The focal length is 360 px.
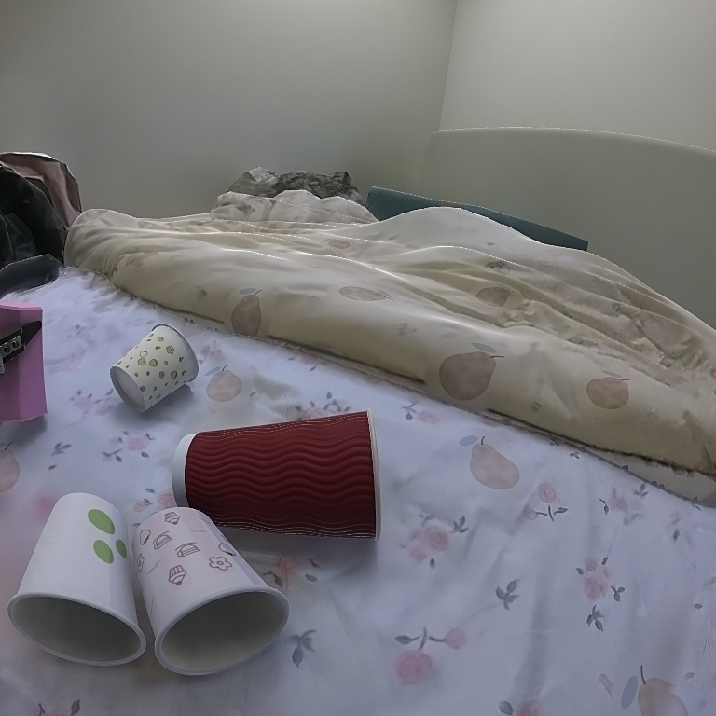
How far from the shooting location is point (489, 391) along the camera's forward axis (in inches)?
13.83

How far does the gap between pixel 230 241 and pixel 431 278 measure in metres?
0.419

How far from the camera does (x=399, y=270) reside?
65.4 centimetres

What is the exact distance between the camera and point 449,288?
0.577m

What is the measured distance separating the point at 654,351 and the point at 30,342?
0.728m

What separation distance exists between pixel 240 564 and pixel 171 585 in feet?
0.116

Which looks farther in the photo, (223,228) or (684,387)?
(223,228)

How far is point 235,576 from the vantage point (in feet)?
0.426

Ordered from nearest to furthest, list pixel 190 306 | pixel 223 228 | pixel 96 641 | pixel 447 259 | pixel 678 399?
pixel 96 641, pixel 678 399, pixel 190 306, pixel 447 259, pixel 223 228

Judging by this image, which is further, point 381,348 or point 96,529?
point 381,348

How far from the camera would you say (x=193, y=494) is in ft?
0.633

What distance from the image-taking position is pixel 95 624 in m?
0.123

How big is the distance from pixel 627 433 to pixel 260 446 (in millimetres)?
341

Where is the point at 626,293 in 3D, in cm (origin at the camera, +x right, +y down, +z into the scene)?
(50.1, -12.1, 53.3)

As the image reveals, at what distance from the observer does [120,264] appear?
0.587m

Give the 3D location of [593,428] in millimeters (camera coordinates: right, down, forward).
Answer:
(240, 72, 308)

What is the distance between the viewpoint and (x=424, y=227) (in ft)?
2.705

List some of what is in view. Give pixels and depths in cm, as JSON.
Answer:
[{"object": "white paper cup", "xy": [83, 541], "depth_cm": 12.3}, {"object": "cream pear print duvet", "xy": [516, 307], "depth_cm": 53.5}, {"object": "cream printed paper cup", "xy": [149, 380], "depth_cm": 28.8}, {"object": "red ribbed paper cup", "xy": [220, 482], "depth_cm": 19.3}, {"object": "cartoon paper cup", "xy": [183, 582], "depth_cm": 11.8}]
